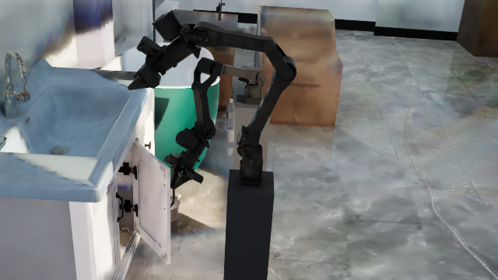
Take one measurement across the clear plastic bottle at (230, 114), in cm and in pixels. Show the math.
Actual size ≈ 21.9 cm
Opposite edges: (230, 129), (231, 98)
Size in the image = sqrt((231 - 230)^2 + (129 - 98)^2) = 31 px
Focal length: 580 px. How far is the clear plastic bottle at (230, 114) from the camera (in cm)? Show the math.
Depth = focal length * actual size / size in the image = 580 * 21.9 / 31 = 409.7 cm
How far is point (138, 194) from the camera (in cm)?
240.2
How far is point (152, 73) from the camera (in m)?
1.561
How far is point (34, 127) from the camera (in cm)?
222.2
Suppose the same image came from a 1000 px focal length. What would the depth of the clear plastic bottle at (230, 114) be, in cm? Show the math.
Depth = focal length * actual size / size in the image = 1000 * 21.9 / 31 = 706.5 cm
